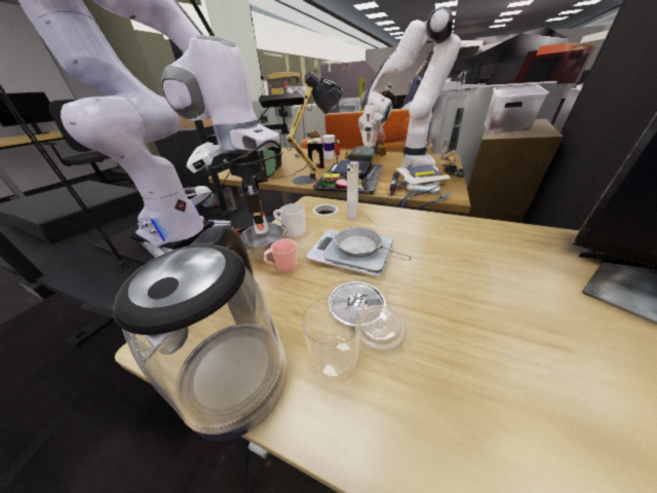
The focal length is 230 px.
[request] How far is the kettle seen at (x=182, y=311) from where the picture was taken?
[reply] 202 mm
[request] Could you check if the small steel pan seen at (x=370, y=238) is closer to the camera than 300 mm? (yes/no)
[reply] no
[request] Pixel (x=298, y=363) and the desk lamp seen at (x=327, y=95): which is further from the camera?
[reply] the desk lamp seen at (x=327, y=95)
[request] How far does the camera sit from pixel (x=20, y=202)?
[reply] 994 mm
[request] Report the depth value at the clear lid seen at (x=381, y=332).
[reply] 405 mm
